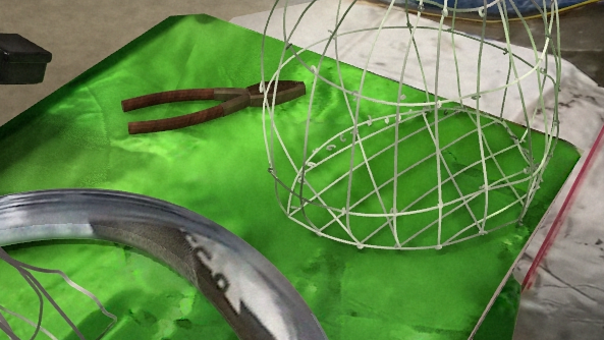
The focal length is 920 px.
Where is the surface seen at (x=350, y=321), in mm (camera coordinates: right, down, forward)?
(39, 119, 732)

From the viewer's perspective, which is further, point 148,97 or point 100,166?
point 148,97

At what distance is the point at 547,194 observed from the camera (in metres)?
0.85

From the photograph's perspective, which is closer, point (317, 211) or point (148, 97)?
point (317, 211)

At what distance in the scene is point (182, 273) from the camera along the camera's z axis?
74.5 centimetres

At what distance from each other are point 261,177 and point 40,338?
0.833 ft

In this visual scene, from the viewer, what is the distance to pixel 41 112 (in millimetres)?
932

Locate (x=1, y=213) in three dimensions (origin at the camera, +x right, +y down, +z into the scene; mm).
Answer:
(-251, 36, 771)

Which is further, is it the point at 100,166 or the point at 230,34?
the point at 230,34

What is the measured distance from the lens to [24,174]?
858mm

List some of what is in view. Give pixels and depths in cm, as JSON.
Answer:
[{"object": "brown pliers", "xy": [242, 99], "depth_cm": 93.4}]

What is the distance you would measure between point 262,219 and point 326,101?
0.626 feet

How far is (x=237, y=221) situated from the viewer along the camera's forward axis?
817 mm

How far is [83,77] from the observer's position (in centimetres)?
98.1

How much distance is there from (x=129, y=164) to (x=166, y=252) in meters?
0.15

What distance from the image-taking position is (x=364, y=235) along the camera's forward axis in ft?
2.65

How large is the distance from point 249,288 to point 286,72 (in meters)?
0.35

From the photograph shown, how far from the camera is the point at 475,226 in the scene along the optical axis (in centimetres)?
81.9
